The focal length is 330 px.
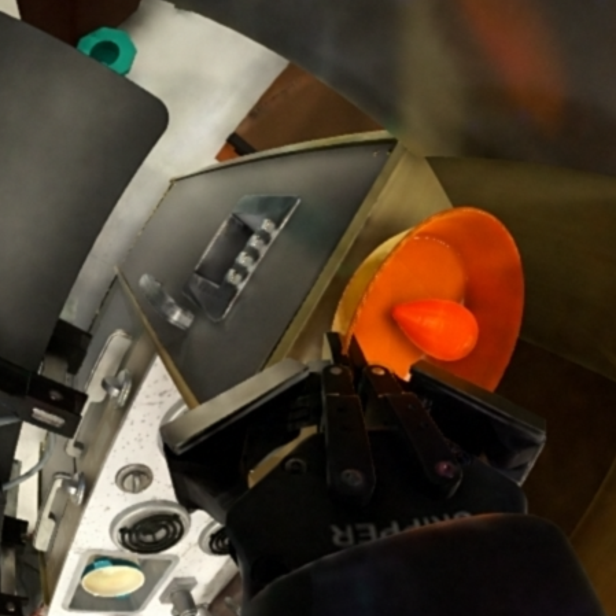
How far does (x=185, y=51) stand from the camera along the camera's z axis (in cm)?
68.4

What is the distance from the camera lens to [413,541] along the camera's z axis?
0.124 feet

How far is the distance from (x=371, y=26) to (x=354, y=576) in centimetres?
17.1

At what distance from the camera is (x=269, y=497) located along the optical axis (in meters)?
0.070

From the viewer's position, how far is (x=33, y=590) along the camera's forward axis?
0.532m

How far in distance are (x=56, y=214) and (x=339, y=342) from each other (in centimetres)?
16.3

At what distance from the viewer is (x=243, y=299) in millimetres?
269

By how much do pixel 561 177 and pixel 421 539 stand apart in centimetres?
22.3

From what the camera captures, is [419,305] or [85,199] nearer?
[85,199]

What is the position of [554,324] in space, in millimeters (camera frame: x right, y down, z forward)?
(305, 14, 332)

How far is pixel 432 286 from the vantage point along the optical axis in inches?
8.39

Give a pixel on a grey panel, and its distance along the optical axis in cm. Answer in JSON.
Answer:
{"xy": [284, 222], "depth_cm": 28.4}

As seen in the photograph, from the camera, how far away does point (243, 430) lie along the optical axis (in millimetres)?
91

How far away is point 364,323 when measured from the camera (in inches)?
7.68

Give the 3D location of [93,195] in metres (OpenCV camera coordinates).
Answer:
(-0.114, -0.064, 0.147)

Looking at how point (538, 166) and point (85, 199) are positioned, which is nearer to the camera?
point (85, 199)

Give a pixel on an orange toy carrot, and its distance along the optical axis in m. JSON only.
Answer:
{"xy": [460, 331], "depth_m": 0.191}

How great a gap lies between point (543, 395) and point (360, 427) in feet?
1.487

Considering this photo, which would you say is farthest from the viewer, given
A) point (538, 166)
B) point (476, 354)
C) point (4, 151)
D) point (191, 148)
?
point (191, 148)
